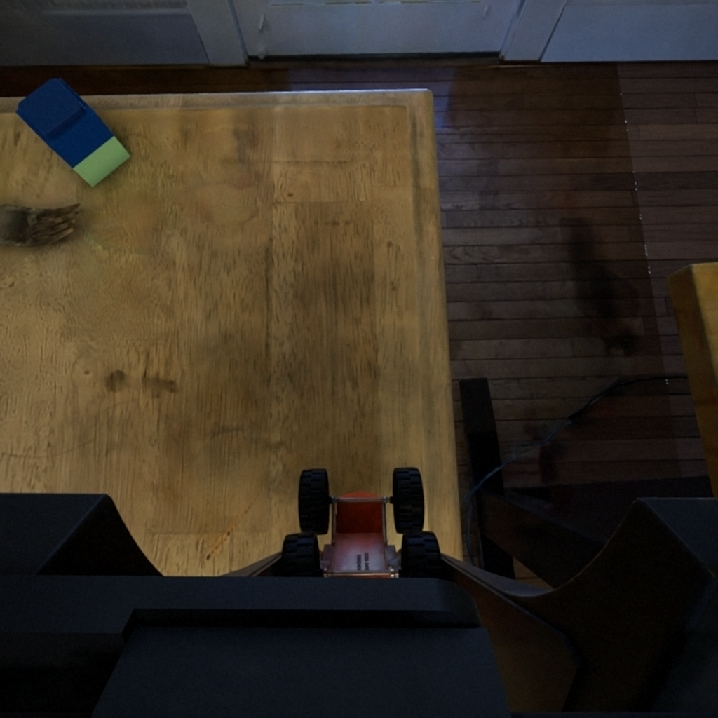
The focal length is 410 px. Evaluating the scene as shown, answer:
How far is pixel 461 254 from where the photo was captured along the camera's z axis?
1233 millimetres

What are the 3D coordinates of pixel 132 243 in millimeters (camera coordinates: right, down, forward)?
(-143, -73, 262)

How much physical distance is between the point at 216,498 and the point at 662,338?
135.5 centimetres

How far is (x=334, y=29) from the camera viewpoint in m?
1.257

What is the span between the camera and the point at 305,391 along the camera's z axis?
246mm

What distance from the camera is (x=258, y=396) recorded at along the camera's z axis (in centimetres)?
24.5

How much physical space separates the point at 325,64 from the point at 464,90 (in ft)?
1.495

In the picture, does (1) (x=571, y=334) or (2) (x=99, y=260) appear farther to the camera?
(1) (x=571, y=334)

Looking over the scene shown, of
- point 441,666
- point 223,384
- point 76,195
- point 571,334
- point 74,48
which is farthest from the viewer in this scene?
point 74,48

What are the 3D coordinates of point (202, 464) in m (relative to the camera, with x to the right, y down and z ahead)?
(-0.090, 0.061, 0.238)

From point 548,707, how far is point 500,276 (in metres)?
1.254

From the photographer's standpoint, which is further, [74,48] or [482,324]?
[74,48]

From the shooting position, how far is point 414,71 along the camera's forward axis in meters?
1.349

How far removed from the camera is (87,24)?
1212mm

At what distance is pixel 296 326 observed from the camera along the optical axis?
25.3 centimetres

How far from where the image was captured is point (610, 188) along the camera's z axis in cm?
127.6
